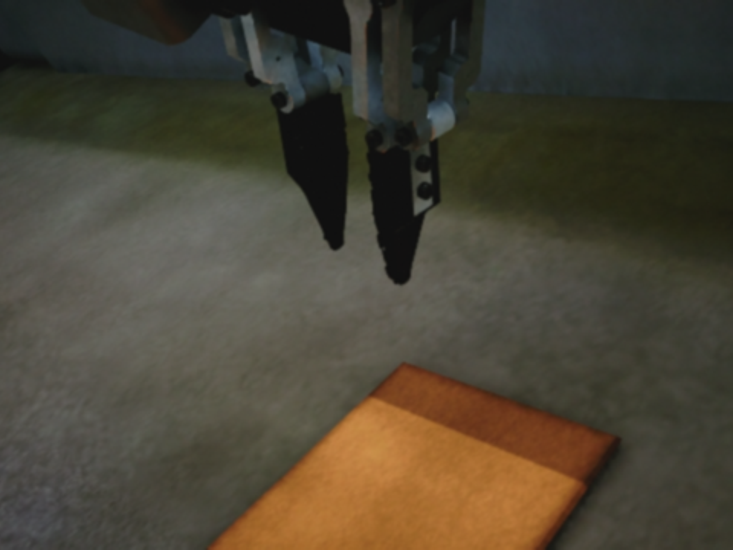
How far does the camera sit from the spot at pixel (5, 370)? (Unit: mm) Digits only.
554
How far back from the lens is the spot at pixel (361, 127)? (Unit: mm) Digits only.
676
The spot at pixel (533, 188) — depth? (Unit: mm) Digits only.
504
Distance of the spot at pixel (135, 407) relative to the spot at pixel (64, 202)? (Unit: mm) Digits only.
367
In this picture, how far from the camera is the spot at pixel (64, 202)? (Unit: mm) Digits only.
779
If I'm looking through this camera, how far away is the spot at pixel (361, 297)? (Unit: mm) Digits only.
474
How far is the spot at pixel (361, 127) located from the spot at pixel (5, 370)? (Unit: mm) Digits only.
299
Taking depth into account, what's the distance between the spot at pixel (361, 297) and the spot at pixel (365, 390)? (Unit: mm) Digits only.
79
